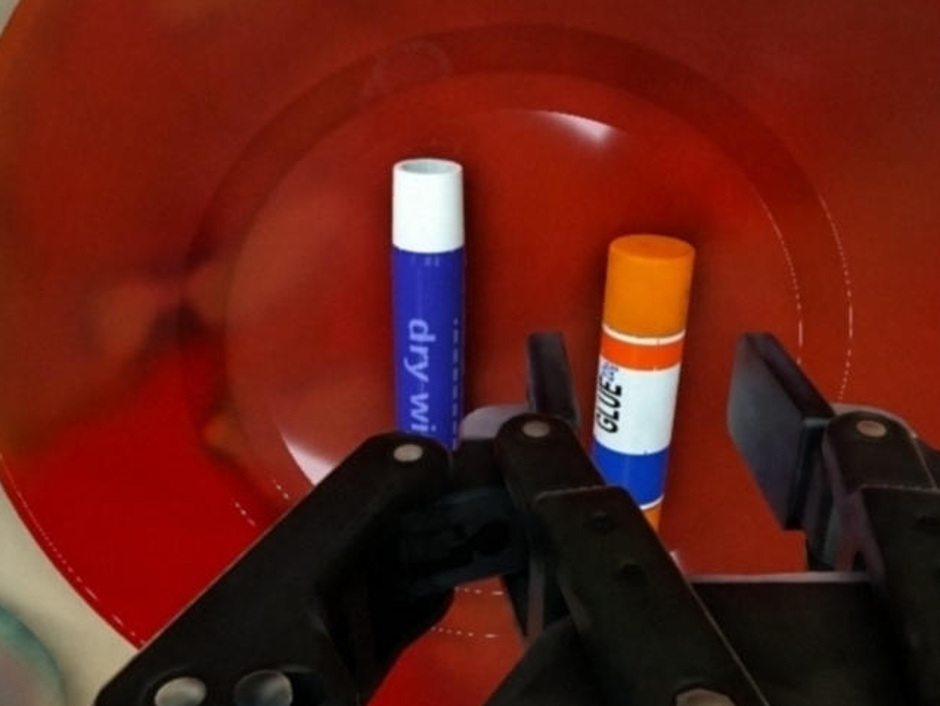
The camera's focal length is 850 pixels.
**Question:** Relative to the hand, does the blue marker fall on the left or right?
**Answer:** left

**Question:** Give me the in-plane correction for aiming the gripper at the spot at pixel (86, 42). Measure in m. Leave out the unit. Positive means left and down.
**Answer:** 0.111, -0.059

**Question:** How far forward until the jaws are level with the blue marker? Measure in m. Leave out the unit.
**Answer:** 0.031

